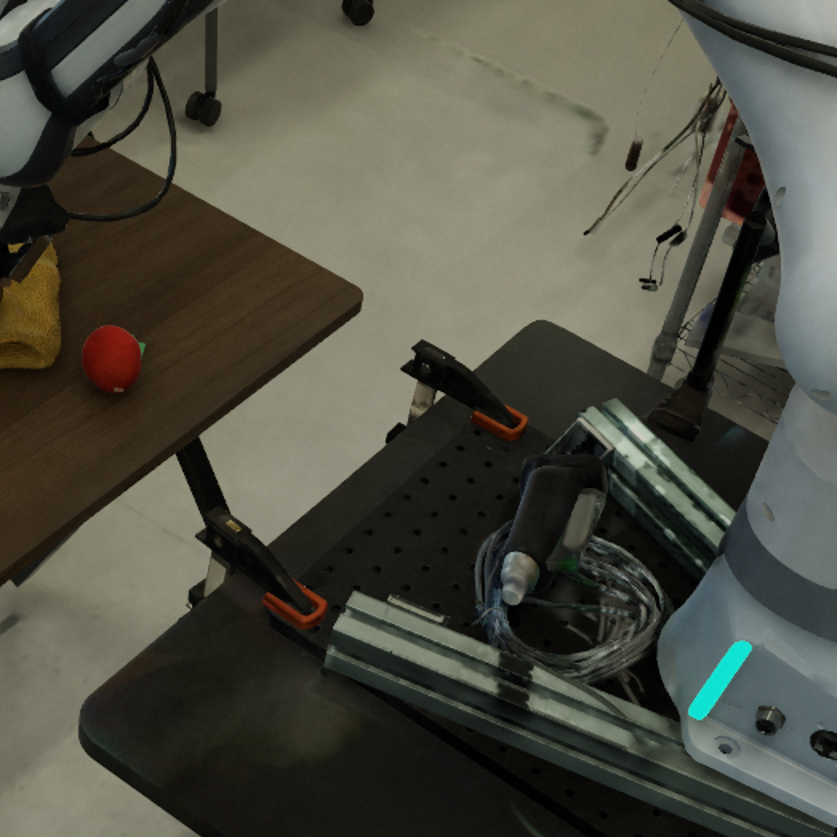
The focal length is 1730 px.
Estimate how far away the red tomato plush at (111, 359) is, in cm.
140.6
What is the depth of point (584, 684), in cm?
111.0
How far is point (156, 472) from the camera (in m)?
2.402
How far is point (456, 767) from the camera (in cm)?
111.4
